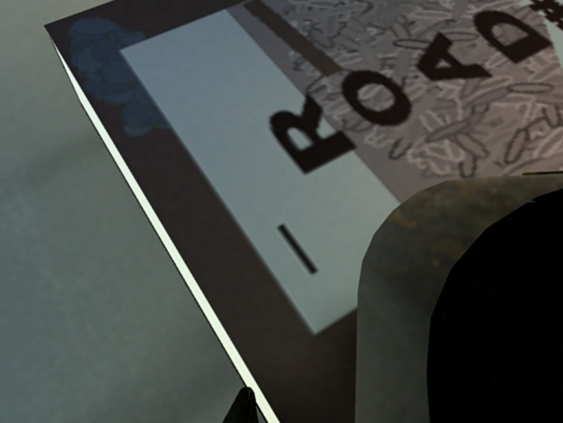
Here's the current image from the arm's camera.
If I'm looking through this camera, how far away is point 523,93? -> 5.8 in
What's the as-the-crow-flies distance from point 401,72 to point 55,379? -> 7.4 in
Is point 401,72 more distant from the camera than 10 in? Return a boolean. -> false
Give me the range from the camera to point 55,379. -> 8.9 in
Estimate the distance between the camera and point 370,143. -> 5.4 in
Compare the depth of point 181,83 and point 298,298; which is closer to the camera? -> point 298,298
what depth is point 552,23 at -> 6.4 in
